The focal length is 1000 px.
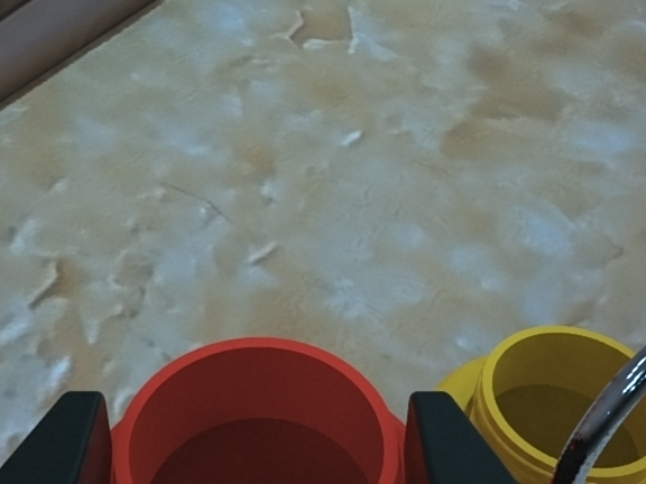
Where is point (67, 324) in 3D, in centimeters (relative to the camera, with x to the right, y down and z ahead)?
(-8.6, 2.8, 33.3)

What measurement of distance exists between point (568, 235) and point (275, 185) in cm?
11.5

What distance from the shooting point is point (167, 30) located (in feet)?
1.565

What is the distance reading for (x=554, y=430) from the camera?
0.197 meters

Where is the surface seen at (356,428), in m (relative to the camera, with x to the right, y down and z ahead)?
(0.004, 0.022, 0.117)

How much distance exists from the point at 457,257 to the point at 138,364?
0.126m

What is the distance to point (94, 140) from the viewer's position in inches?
16.09

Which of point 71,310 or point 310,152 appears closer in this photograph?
point 71,310

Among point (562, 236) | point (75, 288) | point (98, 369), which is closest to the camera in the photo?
point (98, 369)

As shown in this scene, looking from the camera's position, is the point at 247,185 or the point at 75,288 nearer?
the point at 75,288

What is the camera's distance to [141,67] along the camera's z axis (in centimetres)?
45.1

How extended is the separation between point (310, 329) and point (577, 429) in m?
0.252

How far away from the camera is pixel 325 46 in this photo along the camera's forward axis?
1.568 feet

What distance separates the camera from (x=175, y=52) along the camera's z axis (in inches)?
18.25

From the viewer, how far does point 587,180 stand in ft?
1.366

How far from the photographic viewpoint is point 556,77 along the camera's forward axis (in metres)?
0.474

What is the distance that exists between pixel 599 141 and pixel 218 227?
17.5 centimetres
